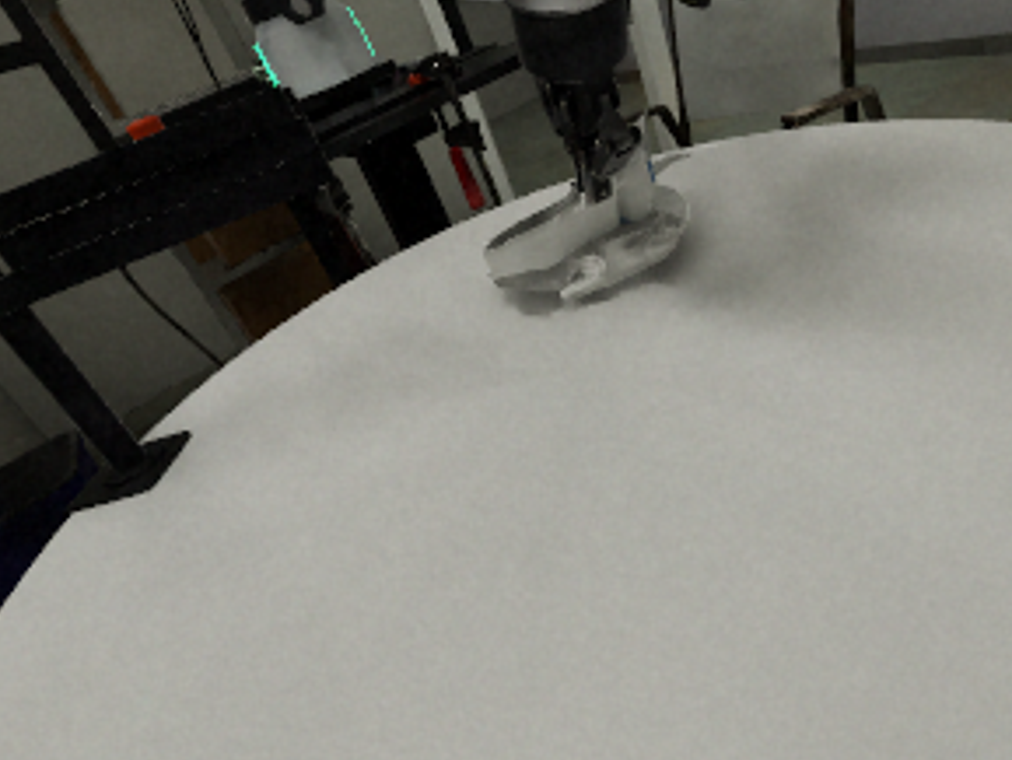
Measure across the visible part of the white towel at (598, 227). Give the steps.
Real size ~ 8.7 cm
Edges: (569, 192), (635, 272)
Apparent size = sqrt((635 - 569)**2 + (272 - 192)**2) = 104 px
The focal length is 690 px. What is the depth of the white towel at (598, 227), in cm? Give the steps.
Distance = focal length * real size / apparent size = 690 * 8.7 / 104 = 57.7 cm
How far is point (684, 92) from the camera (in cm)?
161.0
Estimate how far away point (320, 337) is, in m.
0.72
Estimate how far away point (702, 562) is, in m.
0.33
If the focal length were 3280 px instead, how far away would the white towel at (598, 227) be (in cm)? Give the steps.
Distance = focal length * real size / apparent size = 3280 * 8.7 / 104 = 274.4 cm
